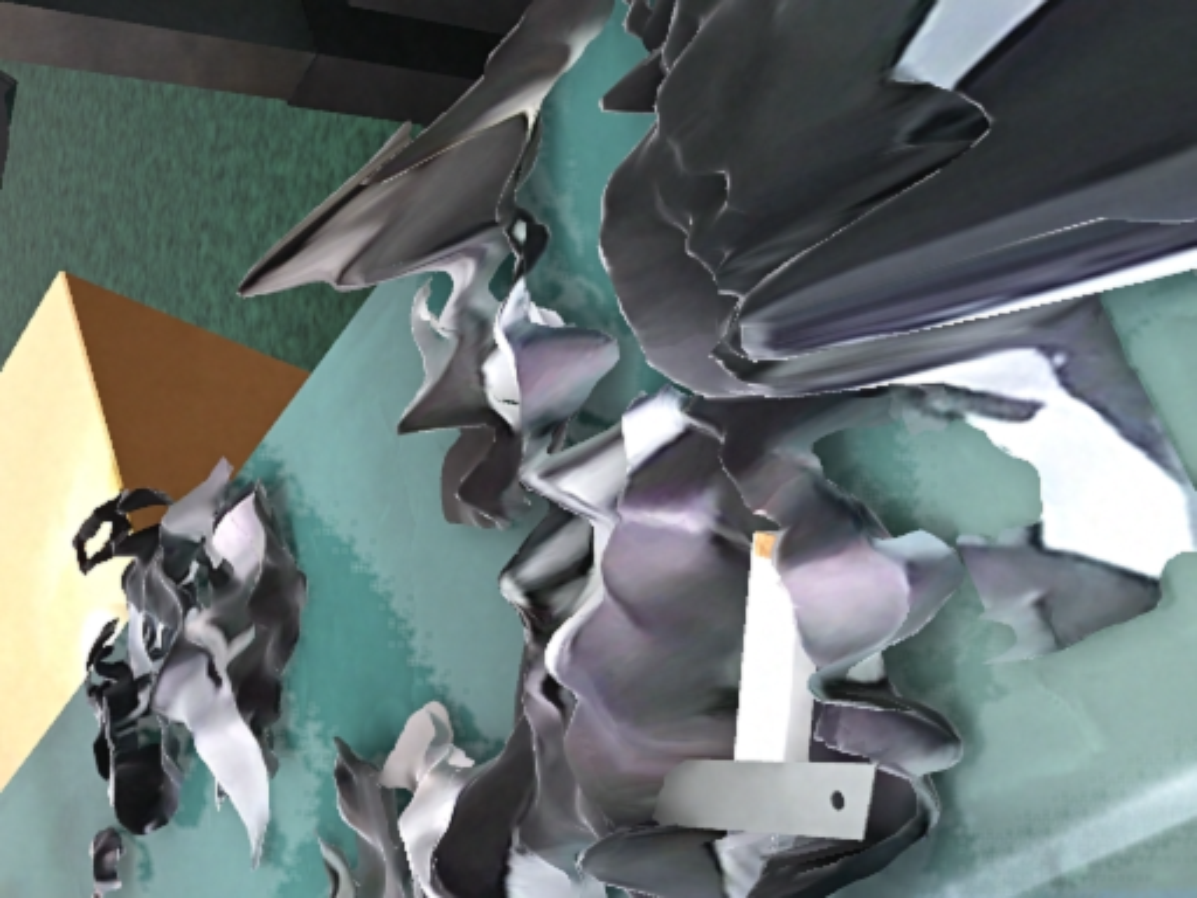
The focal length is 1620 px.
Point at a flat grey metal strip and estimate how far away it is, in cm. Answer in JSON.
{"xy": [749, 789], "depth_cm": 41.7}
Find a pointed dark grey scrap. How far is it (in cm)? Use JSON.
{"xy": [438, 199], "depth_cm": 51.7}
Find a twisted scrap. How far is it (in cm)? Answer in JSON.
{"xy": [517, 354], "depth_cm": 48.7}
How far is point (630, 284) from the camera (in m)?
0.404
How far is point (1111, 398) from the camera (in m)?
0.340
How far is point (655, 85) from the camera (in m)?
0.420
